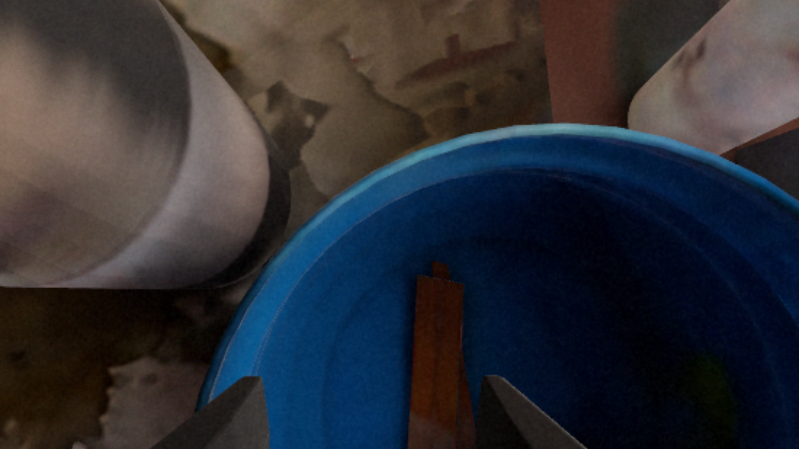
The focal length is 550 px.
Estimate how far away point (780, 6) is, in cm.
18.2
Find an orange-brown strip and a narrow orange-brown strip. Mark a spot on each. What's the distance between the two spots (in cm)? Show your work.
Orange-brown strip: at (433, 438), depth ≈ 25.4 cm
Narrow orange-brown strip: at (464, 442), depth ≈ 25.6 cm
Offset in the image plane ≈ 1.5 cm
Depth offset = 25.6 − 25.4 = 0.2 cm
Distance = √(offset in the image plane² + depth offset²) = √(1.5² + 0.2²) = 1.5 cm
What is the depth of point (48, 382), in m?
0.281
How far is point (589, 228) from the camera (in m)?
0.244
